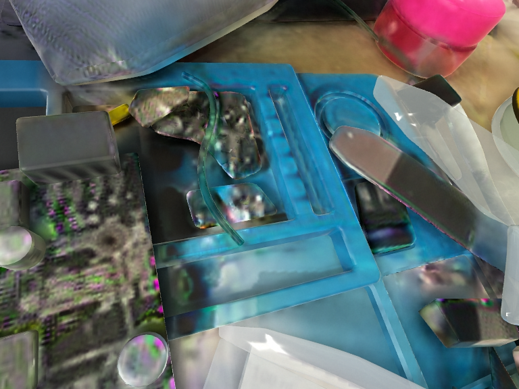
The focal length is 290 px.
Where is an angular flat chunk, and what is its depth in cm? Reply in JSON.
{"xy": [161, 105], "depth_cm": 8.8}
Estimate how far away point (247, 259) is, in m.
0.081
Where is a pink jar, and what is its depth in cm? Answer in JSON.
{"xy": [440, 61], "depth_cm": 13.4}
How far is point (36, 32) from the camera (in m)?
0.071
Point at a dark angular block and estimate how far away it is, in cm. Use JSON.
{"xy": [468, 315], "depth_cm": 7.6}
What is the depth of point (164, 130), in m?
0.088
